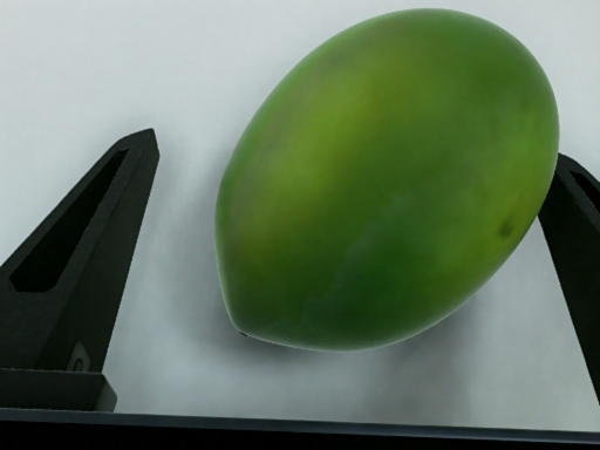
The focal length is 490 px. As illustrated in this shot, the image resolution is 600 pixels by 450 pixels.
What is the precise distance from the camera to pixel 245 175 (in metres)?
0.094

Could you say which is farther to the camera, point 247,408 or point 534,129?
point 247,408

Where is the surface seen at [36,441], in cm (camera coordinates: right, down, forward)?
(-2.6, 2.2, 4.9)

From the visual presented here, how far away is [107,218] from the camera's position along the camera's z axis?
9.3 centimetres

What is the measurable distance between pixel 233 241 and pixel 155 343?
0.061 meters

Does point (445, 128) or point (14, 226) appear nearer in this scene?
point (445, 128)

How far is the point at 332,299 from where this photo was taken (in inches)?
3.42

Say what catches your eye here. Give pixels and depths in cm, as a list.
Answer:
- green lime (386,124): 8.1 cm

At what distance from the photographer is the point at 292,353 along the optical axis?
0.140 meters

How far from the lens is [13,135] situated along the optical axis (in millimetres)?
145

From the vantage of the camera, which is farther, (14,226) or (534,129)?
(14,226)

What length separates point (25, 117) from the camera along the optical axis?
0.146 meters

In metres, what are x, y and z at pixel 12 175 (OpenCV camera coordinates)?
(-0.085, -0.015, 0.144)

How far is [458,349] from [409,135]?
0.273 feet

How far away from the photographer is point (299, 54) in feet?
0.487

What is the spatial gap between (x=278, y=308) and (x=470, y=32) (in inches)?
2.45

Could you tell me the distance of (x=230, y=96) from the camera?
147 mm

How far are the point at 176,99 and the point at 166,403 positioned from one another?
0.089 meters
